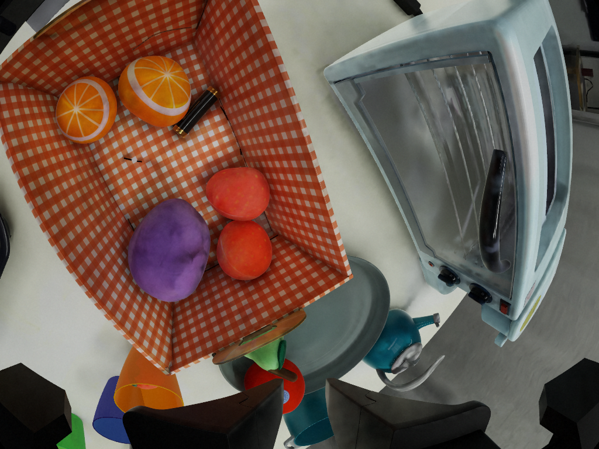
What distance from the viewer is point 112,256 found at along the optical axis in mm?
160

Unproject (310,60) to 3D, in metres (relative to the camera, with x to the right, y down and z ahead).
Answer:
(0.012, -0.172, 0.229)

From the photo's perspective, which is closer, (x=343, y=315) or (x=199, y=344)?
(x=199, y=344)

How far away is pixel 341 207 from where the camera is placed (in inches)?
11.86

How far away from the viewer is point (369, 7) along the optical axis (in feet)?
0.748

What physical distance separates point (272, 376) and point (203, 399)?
0.504ft

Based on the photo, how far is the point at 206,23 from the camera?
0.147 m

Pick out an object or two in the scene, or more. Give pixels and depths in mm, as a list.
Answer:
- battery (193,117): 189 mm
- toy orange (93,109): 127 mm
- light blue toaster oven (424,131): 167 mm
- red fruit plushie (248,194): 197 mm
- purple plum plushie (173,238): 165 mm
- teal kettle (395,338): 361 mm

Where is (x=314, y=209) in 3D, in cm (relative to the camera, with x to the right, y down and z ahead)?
(1.1, -1.1, 18.6)

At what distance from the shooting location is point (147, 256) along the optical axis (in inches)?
6.22

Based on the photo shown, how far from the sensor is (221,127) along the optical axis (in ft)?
0.695

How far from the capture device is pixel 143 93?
140mm

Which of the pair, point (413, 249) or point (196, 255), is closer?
point (196, 255)

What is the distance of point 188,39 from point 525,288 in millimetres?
396

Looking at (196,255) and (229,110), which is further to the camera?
(229,110)

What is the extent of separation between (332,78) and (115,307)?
10.18 inches

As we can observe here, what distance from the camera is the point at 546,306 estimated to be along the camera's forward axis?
62.3cm

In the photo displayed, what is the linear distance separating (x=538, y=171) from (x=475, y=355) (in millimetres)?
993
